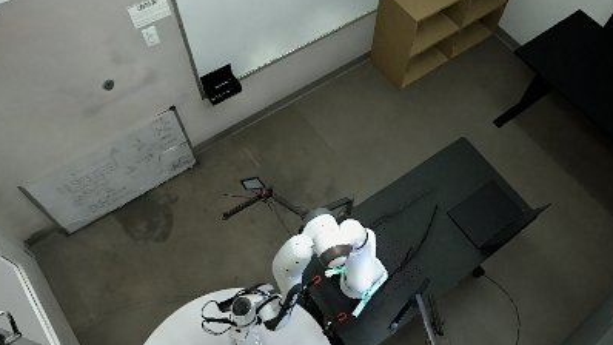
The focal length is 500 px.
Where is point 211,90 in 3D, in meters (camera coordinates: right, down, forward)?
(-0.572, -0.511, 3.175)

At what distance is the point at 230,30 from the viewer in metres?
2.885

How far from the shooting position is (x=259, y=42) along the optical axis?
3107mm

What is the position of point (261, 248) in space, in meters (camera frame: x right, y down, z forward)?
(-0.279, 0.488, 3.287)

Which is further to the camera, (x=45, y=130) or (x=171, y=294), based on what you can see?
(x=171, y=294)

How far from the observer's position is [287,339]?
231.9 centimetres

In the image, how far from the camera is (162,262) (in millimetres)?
3257

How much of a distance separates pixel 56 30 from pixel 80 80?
1.079ft

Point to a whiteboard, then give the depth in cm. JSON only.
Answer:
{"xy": [113, 182], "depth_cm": 326.4}

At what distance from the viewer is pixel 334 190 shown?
348.1 cm

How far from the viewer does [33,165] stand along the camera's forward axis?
283.0cm

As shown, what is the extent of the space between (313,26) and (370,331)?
2.002m

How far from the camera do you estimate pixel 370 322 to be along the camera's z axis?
7.380 feet

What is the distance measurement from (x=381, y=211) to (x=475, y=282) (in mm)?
1089

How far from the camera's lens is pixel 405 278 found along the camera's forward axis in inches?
91.72

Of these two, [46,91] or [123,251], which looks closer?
[46,91]

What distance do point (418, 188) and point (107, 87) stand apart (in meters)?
1.670

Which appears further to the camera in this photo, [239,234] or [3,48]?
[239,234]
